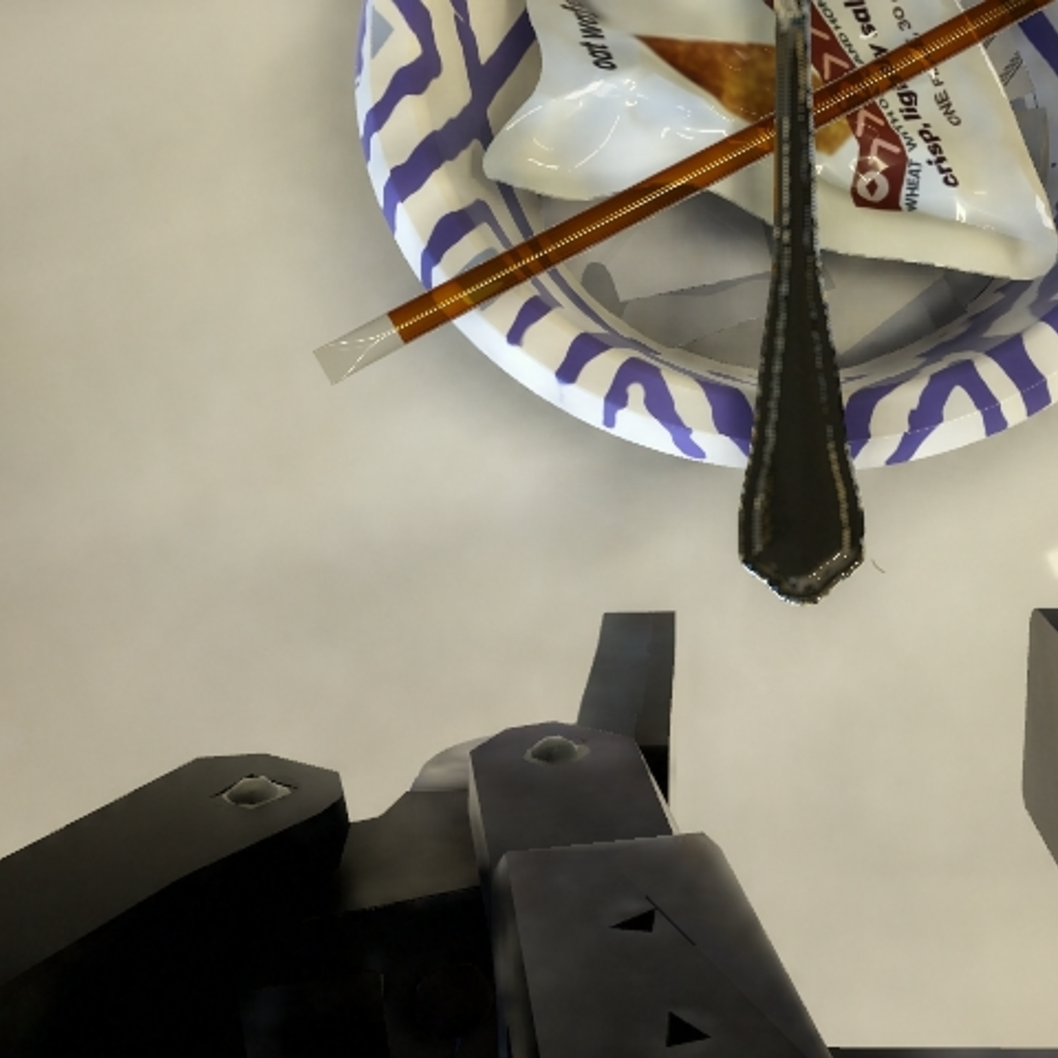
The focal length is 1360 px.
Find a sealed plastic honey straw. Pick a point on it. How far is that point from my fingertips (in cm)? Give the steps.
Where the fingertips would meet: pixel (853, 696), depth ≈ 13.8 cm
Sealed plastic honey straw: pixel (657, 190), depth ≈ 21.9 cm
Forward = object depth − fingertip depth = 21.9 − 13.8 = 8.1 cm
Right of the fingertips ≈ -2.2 cm
Down from the fingertips ≈ -7.1 cm
Total distance = √(forward² + right² + down²) = √(8.1² + (-2.2)² + (-7.1)²) = 11.0 cm
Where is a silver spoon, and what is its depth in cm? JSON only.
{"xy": [801, 508], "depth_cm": 20.1}
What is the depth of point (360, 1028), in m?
0.086
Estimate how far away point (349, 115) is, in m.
0.269
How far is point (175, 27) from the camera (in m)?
0.275
